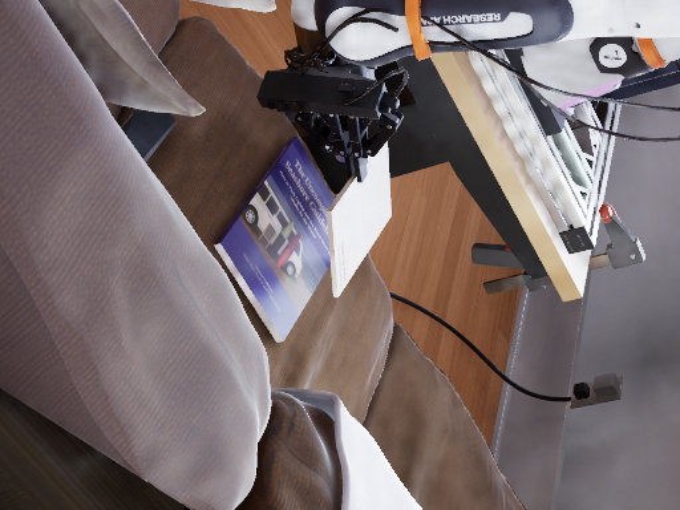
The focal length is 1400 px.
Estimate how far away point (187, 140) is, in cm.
163.5
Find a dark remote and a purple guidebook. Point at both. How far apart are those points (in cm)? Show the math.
Dark remote: pixel (161, 122), depth: about 159.6 cm
Purple guidebook: pixel (292, 239), depth: about 174.1 cm
Difference across the image: about 19.6 cm
Depth difference = 174.1 - 159.6 = 14.5 cm
Straight-line distance = sqrt(difference across the image^2 + depth difference^2) = sqrt(19.6^2 + 14.5^2) = 24.4 cm
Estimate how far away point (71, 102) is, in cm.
80.9
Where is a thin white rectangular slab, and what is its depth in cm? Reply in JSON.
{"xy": [357, 203], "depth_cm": 169.2}
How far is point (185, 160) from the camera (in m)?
1.624
